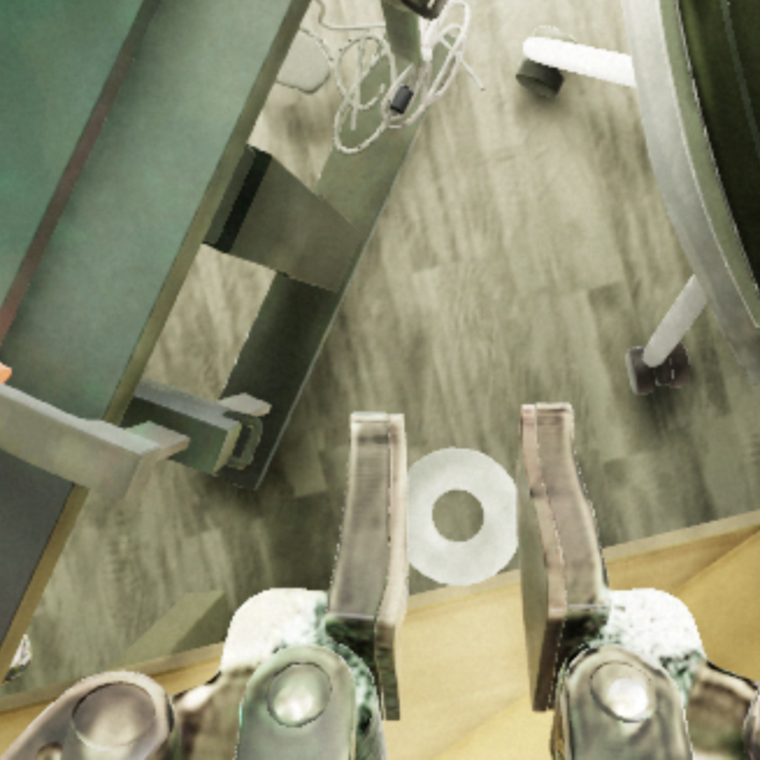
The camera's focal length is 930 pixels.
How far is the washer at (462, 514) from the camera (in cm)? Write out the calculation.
True size ≈ 2.1 cm
Edges: (462, 448), (462, 585)
Size in the image = 585 - 448 = 137 px
Depth = focal length * true size / size in the image = 930 * 2.1 / 137 = 14.3 cm
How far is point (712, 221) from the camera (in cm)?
70.4
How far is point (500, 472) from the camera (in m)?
0.145
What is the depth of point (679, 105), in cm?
70.3
